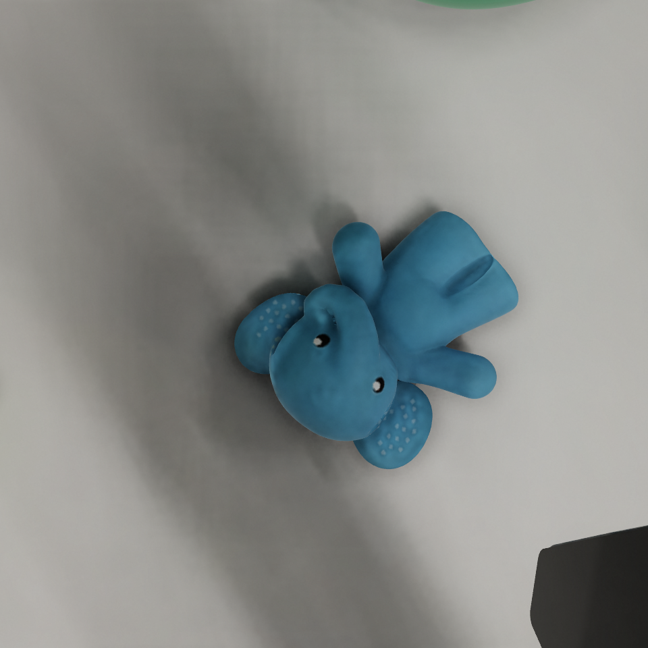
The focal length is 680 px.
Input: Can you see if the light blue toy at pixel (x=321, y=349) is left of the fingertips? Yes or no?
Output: no
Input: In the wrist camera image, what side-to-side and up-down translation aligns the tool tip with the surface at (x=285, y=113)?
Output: right: 0.003m, up: 0.050m
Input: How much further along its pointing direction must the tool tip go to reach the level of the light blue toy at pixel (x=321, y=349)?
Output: approx. 0.133m
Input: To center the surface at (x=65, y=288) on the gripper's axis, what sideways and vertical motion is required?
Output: left: 0.081m, down: 0.013m
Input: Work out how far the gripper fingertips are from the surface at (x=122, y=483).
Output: approx. 0.181m
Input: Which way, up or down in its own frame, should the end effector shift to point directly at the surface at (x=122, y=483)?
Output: down
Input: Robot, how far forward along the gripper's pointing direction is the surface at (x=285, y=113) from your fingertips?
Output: approx. 0.194m
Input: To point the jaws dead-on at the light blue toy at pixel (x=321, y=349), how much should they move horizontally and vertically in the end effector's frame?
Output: right: 0.015m, down: 0.021m
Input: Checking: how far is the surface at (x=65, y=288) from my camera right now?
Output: approx. 0.258m
